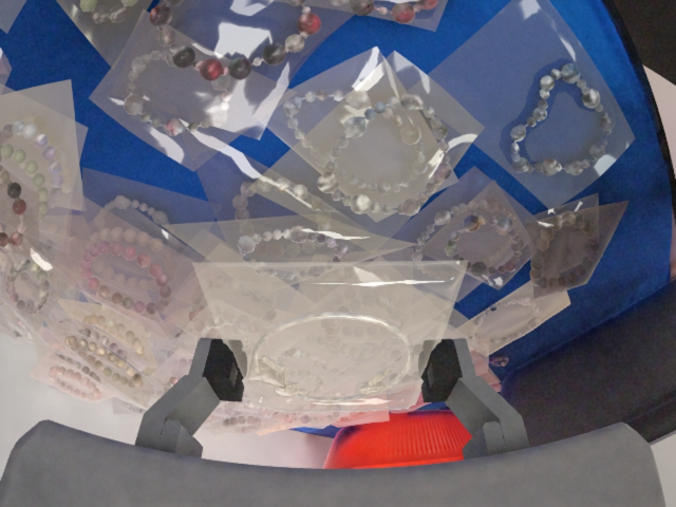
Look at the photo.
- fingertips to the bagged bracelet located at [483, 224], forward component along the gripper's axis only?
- 6.1 centimetres
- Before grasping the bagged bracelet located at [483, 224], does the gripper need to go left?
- No
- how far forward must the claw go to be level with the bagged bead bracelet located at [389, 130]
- 5.8 centimetres
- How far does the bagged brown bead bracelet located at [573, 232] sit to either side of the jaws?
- 13.7 centimetres to the right
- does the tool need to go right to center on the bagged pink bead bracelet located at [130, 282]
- No
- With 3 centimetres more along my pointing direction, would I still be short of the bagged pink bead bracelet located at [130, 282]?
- Yes
